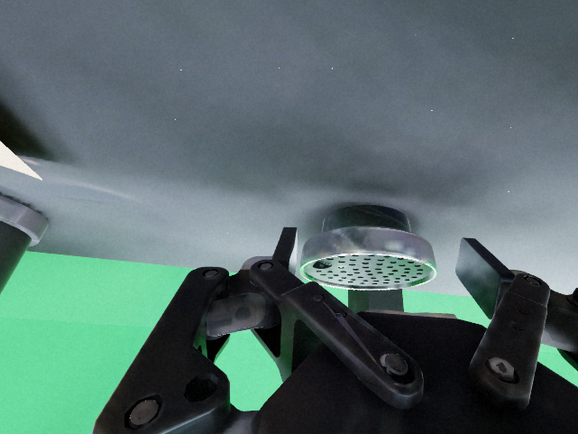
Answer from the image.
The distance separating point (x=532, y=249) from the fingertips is 0.17 m.
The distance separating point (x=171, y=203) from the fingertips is 0.14 m.
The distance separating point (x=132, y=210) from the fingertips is 0.17 m.
